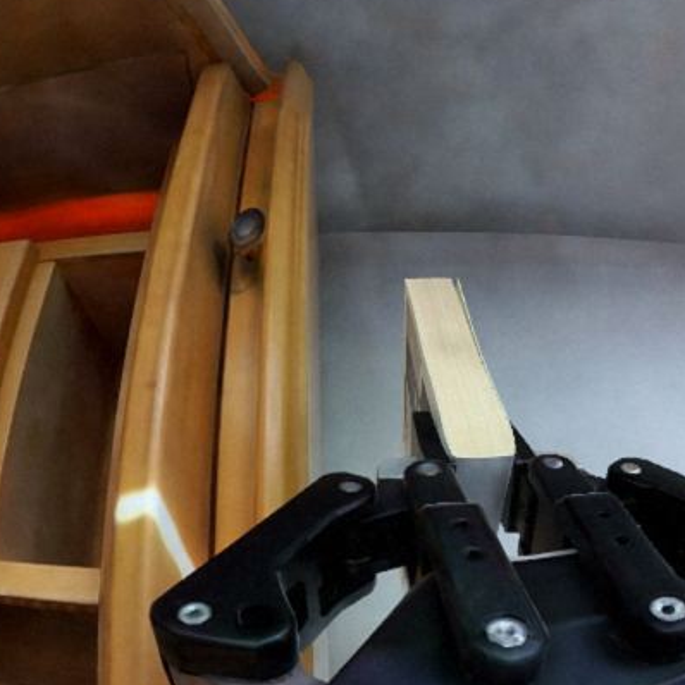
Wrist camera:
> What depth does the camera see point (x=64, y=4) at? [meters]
0.288
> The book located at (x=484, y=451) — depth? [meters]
0.129
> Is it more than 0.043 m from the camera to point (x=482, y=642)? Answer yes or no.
Yes
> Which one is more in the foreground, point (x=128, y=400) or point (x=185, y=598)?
point (x=185, y=598)
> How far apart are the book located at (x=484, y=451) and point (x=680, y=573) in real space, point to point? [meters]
0.056
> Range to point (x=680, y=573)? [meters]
0.100
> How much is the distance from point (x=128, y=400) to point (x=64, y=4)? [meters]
0.275
